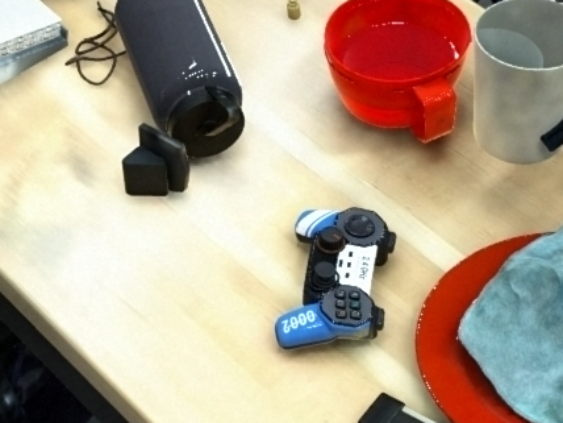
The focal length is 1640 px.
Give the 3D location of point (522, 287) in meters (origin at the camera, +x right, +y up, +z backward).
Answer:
(0.204, -0.065, -1.432)

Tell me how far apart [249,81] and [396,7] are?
0.536 feet

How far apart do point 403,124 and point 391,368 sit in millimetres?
293

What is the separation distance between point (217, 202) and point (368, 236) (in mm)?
166

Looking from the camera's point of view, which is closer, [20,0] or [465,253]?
[465,253]

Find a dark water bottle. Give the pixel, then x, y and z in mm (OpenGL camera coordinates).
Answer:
(169, 24), at (-110, 183, -1609)

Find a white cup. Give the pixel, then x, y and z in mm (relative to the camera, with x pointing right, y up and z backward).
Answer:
(512,117), at (195, 79, -1437)

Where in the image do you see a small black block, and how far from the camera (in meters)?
[153,171], 1.552 meters

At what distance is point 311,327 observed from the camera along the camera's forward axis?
142.2 centimetres

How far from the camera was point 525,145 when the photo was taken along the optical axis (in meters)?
1.46

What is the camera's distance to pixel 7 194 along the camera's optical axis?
5.197 ft

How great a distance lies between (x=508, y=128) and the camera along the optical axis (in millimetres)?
1448

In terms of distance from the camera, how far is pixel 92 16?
5.787ft

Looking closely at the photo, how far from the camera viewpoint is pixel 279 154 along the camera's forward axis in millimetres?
1611

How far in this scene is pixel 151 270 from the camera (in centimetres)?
151.2

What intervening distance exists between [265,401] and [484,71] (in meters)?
0.34

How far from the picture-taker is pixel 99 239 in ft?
5.05

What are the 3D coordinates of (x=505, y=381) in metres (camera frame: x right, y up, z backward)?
(0.185, -0.142, -1.397)
